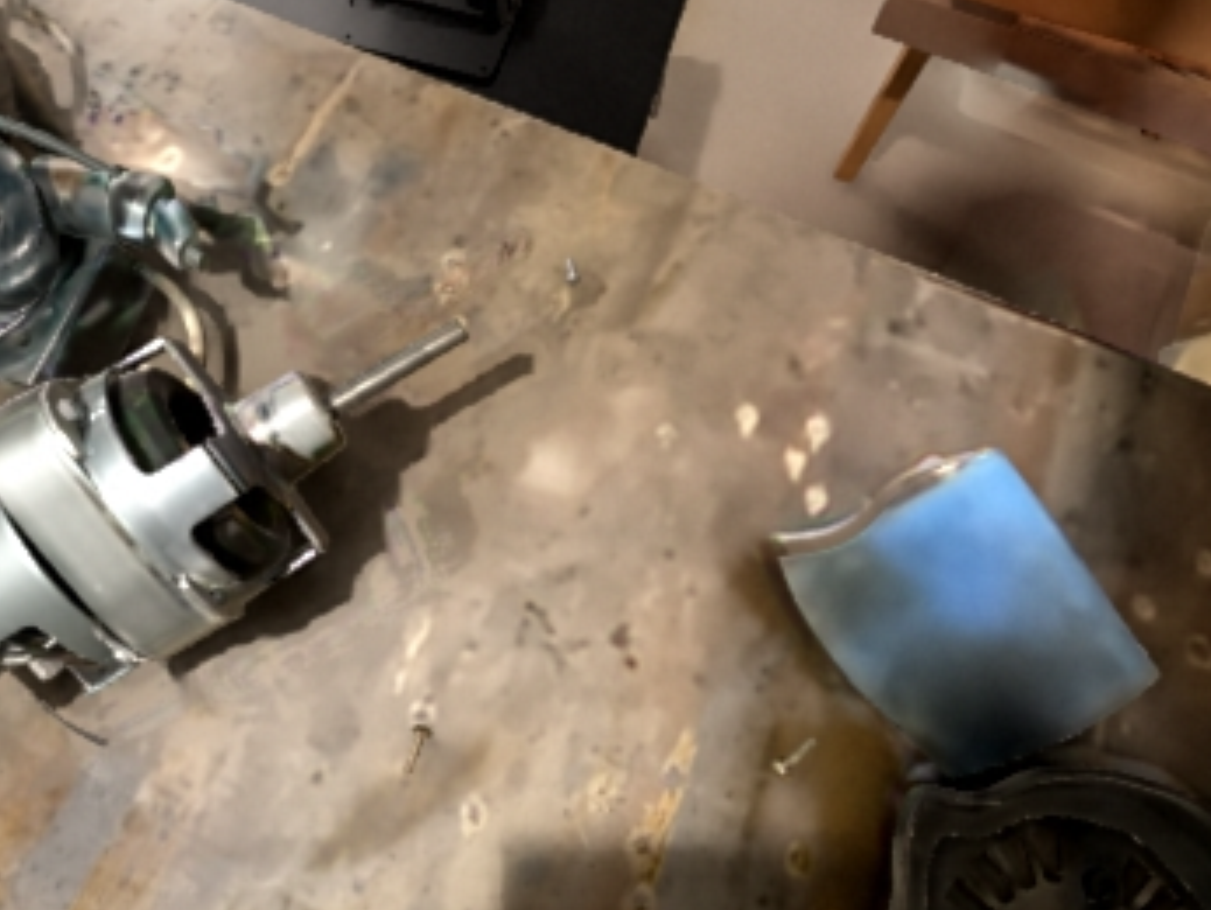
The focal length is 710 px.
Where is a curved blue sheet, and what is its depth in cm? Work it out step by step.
Pixel: (925, 603)
Opposite edges: (860, 692), (1074, 549)
Span in the image = √((1074 - 860)² + (692 - 549)²) = 257 px
True span ≈ 8.2 cm
Depth = focal length · true span / span in the image = 710 · 8.2 / 257 = 22.7 cm
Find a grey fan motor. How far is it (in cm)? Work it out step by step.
Pixel: (78, 565)
Opposite edges: (32, 388), (244, 615)
Span in the image = √((244 - 32)² + (615 - 388)²) = 311 px
True span ≈ 7.4 cm
Depth = focal length · true span / span in the image = 710 · 7.4 / 311 = 16.9 cm
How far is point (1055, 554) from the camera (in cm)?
22.2
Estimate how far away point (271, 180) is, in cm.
28.2
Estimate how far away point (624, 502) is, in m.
0.245
